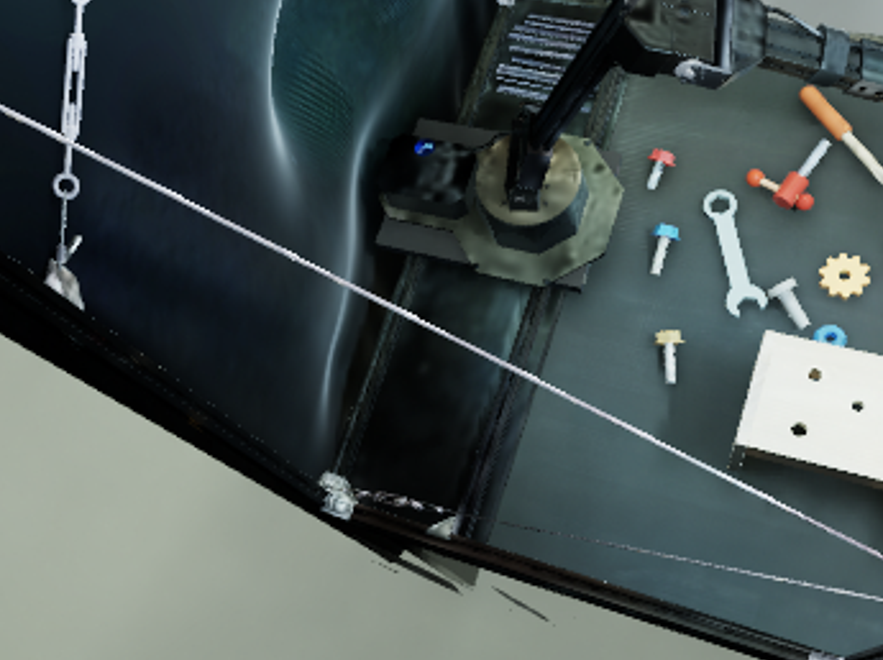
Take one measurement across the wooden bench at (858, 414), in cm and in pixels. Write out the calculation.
Actual size ≈ 13.5 cm
Edges: (842, 480), (874, 353)
Apparent size = √((874 − 842)² + (480 − 353)²) = 131 px
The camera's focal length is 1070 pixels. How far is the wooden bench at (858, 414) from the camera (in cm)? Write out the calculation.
Distance = focal length × actual size / apparent size = 1070 × 13.5 / 131 = 110.3 cm
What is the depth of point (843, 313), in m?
1.235
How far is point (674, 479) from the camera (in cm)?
123.2
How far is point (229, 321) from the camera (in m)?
0.967
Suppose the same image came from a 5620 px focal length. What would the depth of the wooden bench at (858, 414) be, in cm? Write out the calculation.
Distance = focal length × actual size / apparent size = 5620 × 13.5 / 131 = 579.2 cm
